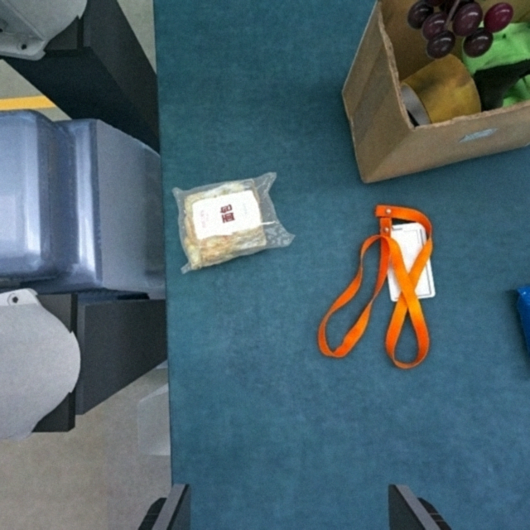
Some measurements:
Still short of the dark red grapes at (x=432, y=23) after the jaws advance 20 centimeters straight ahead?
No.

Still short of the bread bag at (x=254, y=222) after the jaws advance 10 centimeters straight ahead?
Yes.

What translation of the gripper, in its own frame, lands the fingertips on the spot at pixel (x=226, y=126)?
Left by 6.3 centimeters, up by 32.0 centimeters and forward by 28.8 centimeters.

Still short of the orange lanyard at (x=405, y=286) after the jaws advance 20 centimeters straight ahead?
Yes.

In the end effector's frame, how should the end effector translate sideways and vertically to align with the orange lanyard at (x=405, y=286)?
Right by 16.7 centimeters and up by 10.3 centimeters.

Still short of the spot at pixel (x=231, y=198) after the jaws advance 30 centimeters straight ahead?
No.

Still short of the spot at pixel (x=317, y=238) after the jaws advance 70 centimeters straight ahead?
No.

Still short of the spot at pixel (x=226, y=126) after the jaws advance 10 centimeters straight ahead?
Yes.

